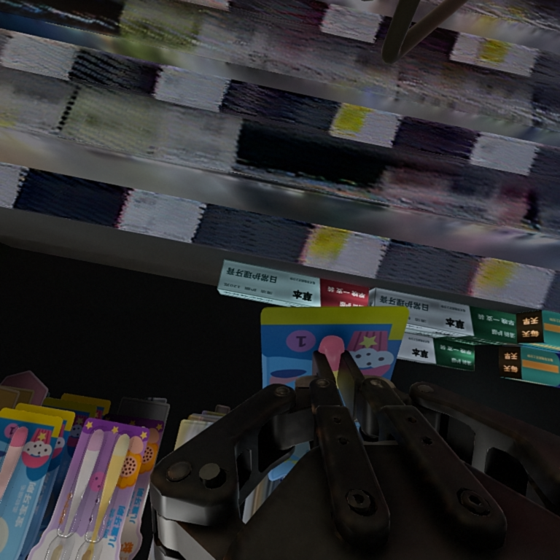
- fingertips → the red white toothpaste box located at (x=293, y=295): 24.4 cm
- depth to the green white toothpaste box located at (x=440, y=354): 48.4 cm
- the green white toothpaste box located at (x=440, y=354) sideways correction: right: 25.5 cm
